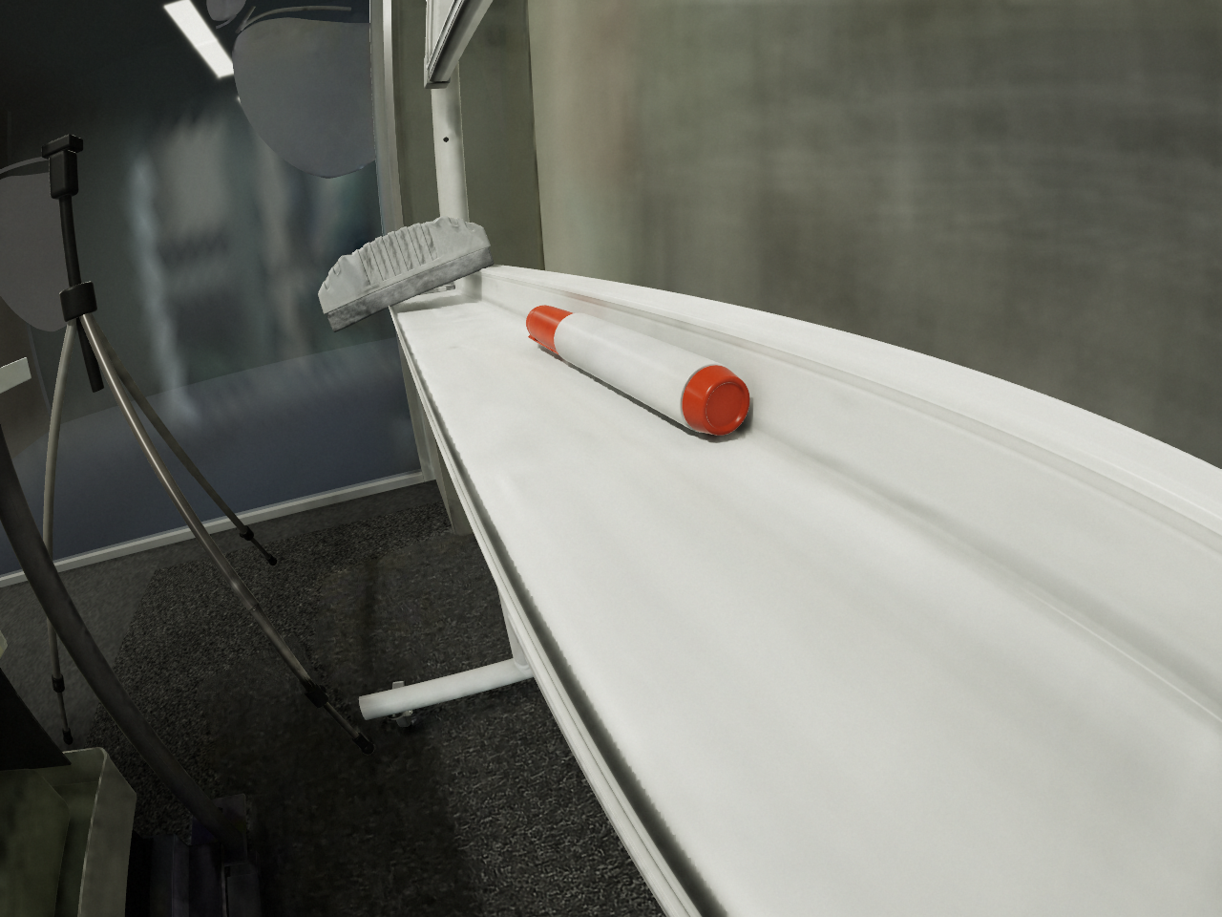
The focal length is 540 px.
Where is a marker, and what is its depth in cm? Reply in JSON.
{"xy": [672, 381], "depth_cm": 13.1}
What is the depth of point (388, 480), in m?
1.58
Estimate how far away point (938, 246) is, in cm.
33.9
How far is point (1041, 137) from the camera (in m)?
0.23
